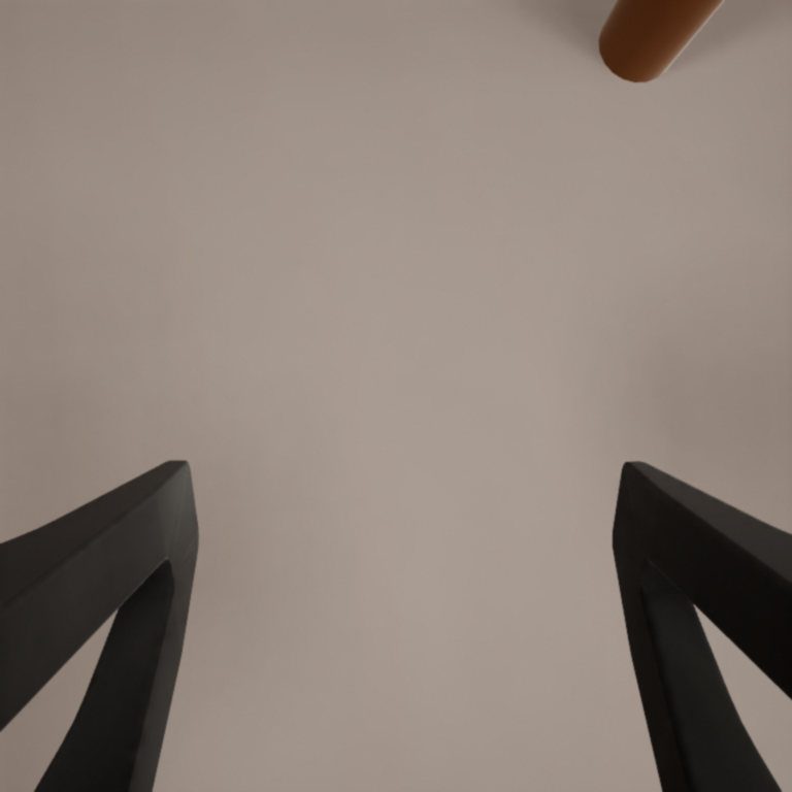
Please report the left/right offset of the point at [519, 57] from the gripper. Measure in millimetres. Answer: Should be 49mm right.
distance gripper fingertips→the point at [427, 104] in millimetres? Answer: 270mm.
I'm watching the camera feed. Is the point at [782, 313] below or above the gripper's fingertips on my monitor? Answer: In the photo, the point at [782, 313] is above the gripper's fingertips.
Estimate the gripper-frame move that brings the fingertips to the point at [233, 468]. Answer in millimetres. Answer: Move the gripper 62mm left, 116mm down and 178mm forward.
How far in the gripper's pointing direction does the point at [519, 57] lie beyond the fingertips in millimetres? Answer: Looks like 285mm.
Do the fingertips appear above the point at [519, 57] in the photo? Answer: No.
